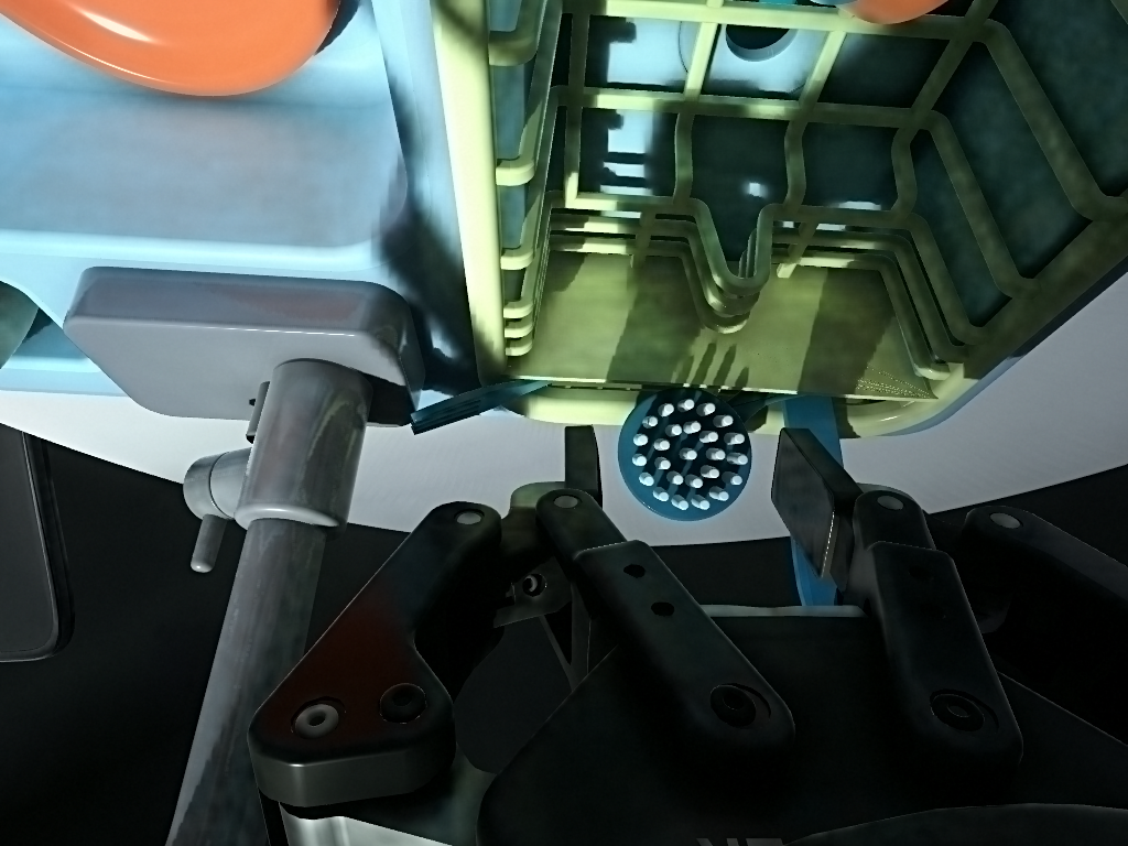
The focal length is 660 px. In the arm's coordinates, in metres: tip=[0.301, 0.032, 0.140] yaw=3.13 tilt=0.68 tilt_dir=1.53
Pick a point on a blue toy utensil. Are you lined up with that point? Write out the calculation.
Blue toy utensil: at (685, 456)
Going straight down, the gripper lands at: (667, 202)
Gap right in the image: about 0.003 m
Gap up in the image: about -0.009 m
Image right, in the arm's axes = (cos(yaw), sin(yaw)) = (cos(3.13), sin(3.13)) = (-1.000, 0.012)
Image up, in the arm's axes = (-sin(yaw), cos(yaw)) = (-0.012, -1.000)
Move = gap right * image right + gap up * image up = 0.003 * (-1.000, 0.012) + (-0.009) * (-0.012, -1.000) = (-0.003, 0.009) m
New position = tip + move = (0.301, 0.032) + (-0.003, 0.009) = (0.298, 0.041) m
Distance to move = sqrt((-0.003)^2 + 0.009^2) = 0.009 m
Lined up (within 0.02 m)? 0.009 < 0.02, so yes
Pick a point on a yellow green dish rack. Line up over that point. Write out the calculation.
Yellow green dish rack: at (588, 340)
Going straight down, the gripper lands at: (667, 202)
Gap right in the image: about -0.025 m
Gap up in the image: about -0.004 m
Image right, in the arm's axes = (cos(yaw), sin(yaw)) = (cos(3.13), sin(3.13)) = (-1.000, 0.012)
Image up, in the arm's axes = (-sin(yaw), cos(yaw)) = (-0.012, -1.000)
Move = gap right * image right + gap up * image up = -0.025 * (-1.000, 0.012) + (-0.004) * (-0.012, -1.000) = (0.025, 0.004) m
New position = tip + move = (0.301, 0.032) + (0.025, 0.004) = (0.326, 0.036) m
Distance to move = sqrt(0.025^2 + 0.004^2) = 0.025 m
Already lined up (within 0.02 m)? 0.025 >= 0.02, so no
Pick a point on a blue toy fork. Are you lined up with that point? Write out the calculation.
Blue toy fork: at (488, 396)
Going straight down, the gripper lands at: (667, 202)
Gap right in the image: about -0.053 m
Gap up in the image: about -0.003 m
Image right, in the arm's axes = (cos(yaw), sin(yaw)) = (cos(3.13), sin(3.13)) = (-1.000, 0.012)
Image up, in the arm's axes = (-sin(yaw), cos(yaw)) = (-0.012, -1.000)
Move = gap right * image right + gap up * image up = -0.053 * (-1.000, 0.012) + (-0.003) * (-0.012, -1.000) = (0.053, 0.002) m
New position = tip + move = (0.301, 0.032) + (0.053, 0.002) = (0.354, 0.034) m
Distance to move = sqrt(0.053^2 + 0.002^2) = 0.053 m
Lined up (within 0.02 m)? 0.053 >= 0.02, so no
